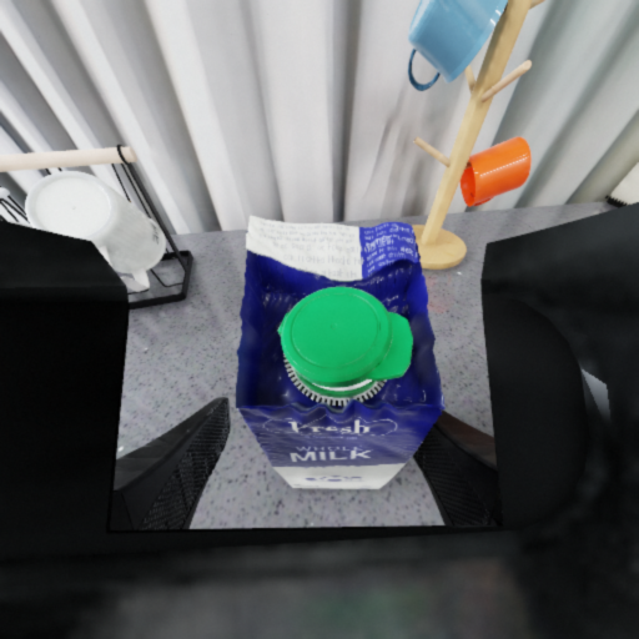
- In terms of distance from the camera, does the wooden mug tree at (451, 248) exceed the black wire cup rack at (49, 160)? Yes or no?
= yes
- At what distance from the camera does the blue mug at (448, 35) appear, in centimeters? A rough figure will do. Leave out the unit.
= 23
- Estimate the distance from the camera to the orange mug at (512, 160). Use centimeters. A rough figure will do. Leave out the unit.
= 31
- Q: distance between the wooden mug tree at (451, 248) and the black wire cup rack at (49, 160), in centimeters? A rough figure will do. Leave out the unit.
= 55
